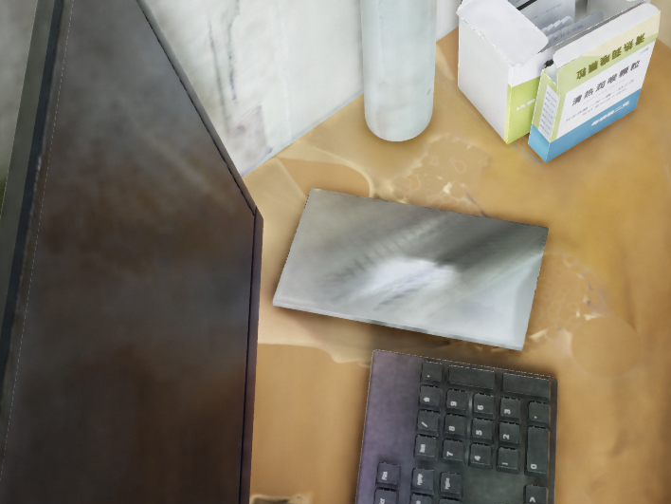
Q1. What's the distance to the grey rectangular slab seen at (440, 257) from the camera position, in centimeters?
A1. 99.4

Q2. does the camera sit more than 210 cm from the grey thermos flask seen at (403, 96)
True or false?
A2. false

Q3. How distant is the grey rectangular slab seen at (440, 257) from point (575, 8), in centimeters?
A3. 26.0

